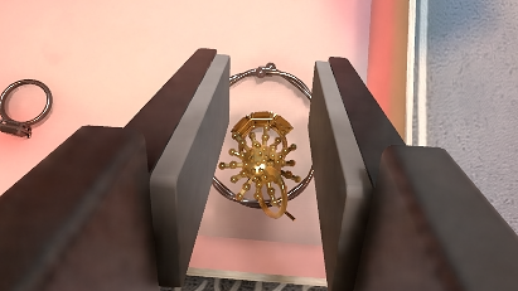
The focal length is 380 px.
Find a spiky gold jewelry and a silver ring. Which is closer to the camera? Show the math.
Spiky gold jewelry: pixel (261, 168), depth ≈ 8.9 cm
Silver ring: pixel (14, 130), depth ≈ 14.6 cm
Compare the depths: 8.9 < 14.6
Answer: spiky gold jewelry
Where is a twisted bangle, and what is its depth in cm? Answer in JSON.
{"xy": [257, 72], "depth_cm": 15.6}
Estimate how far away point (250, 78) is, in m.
0.163
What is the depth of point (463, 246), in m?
0.027
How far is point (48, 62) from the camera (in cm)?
16.0
